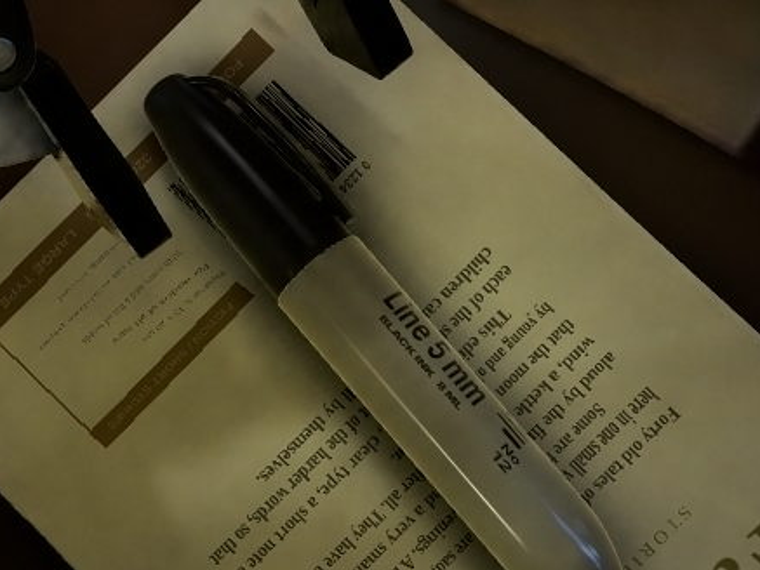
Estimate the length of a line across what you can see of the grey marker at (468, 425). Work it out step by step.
Real size ~ 2.0 cm
Endpoints: (419, 468), (498, 400)
Size in pixels = sqrt((498 - 419)**2 + (468 - 400)**2) = 104 px
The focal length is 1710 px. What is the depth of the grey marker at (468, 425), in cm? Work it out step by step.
Distance from the camera = focal length * real size / size in pixels = 1710 * 2.0 / 104 = 32.9 cm
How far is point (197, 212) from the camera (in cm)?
34.6
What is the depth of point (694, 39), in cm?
37.3
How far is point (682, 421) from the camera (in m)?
0.330
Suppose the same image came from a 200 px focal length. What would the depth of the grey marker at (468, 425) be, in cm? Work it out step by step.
Distance from the camera = focal length * real size / size in pixels = 200 * 2.0 / 104 = 3.8 cm
